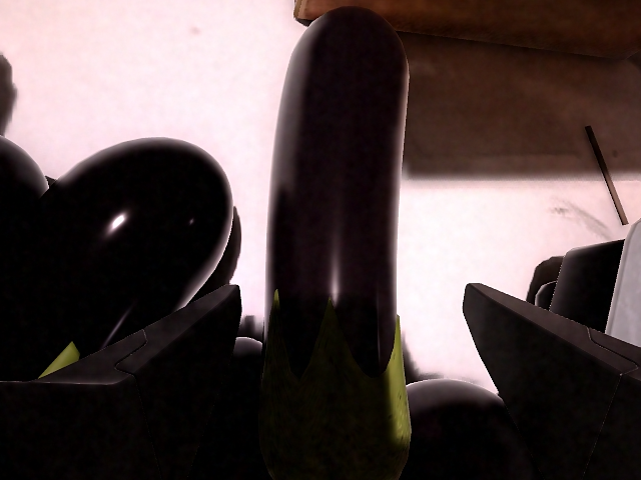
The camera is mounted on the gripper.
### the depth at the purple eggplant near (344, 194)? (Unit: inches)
Approximately 4.7 inches.

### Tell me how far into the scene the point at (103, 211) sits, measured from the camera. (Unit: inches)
Maybe 4.0 inches.

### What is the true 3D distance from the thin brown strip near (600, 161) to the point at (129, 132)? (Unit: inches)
Estimated: 12.5 inches.

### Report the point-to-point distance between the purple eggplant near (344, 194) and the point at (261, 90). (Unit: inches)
They're about 4.2 inches apart.

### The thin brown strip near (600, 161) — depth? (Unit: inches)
That's 10.0 inches.

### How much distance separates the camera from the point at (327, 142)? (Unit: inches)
Somewhere near 5.0 inches.

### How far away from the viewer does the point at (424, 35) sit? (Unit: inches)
Maybe 9.2 inches.

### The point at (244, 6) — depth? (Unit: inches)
It's roughly 7.9 inches from the lens.

